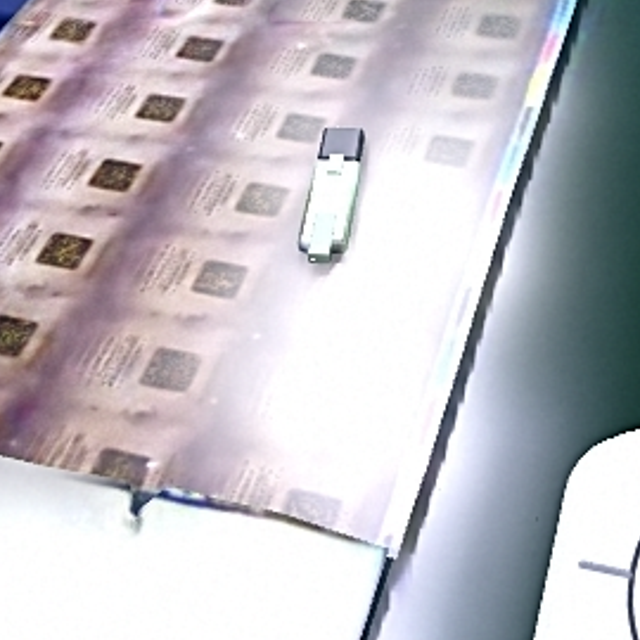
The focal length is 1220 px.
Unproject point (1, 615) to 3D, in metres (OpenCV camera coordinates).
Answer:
(-0.135, 0.126, 0.524)

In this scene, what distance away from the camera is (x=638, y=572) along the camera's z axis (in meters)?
0.51

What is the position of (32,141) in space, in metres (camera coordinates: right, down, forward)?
(-0.176, -0.110, 0.753)

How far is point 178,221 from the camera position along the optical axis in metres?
0.69

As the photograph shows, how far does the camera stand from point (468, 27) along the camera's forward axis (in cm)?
80.5

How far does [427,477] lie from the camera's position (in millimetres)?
574

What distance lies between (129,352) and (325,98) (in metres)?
0.23

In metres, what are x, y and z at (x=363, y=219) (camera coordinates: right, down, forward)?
(0.025, -0.056, 0.681)

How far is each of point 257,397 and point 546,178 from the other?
0.24 meters

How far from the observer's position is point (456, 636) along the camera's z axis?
51.6cm

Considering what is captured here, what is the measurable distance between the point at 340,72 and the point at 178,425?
29.5 centimetres

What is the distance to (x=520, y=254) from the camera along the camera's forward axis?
67.4cm

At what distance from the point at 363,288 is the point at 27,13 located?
36.7 centimetres

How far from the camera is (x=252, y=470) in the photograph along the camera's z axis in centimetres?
56.6

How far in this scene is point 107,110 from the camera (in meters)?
0.77

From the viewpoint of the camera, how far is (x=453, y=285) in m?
0.64
